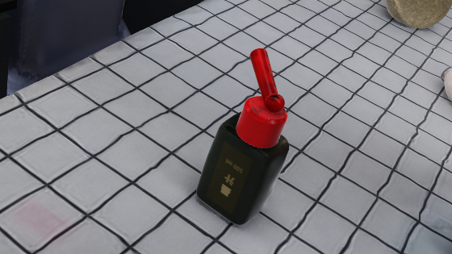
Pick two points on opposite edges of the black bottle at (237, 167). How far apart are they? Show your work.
Real size: about 5.3 cm
Edges: (208, 153), (274, 186)
Apparent size = sqrt((274 - 208)^2 + (186 - 153)^2) = 74 px
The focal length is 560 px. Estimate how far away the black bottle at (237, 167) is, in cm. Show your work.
Distance from the camera = focal length * real size / apparent size = 560 * 5.3 / 74 = 40.1 cm
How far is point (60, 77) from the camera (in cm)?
49.0
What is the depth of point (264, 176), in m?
0.381
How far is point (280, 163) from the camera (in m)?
0.389
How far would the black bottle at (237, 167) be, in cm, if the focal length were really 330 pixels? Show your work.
Distance from the camera = focal length * real size / apparent size = 330 * 5.3 / 74 = 23.6 cm
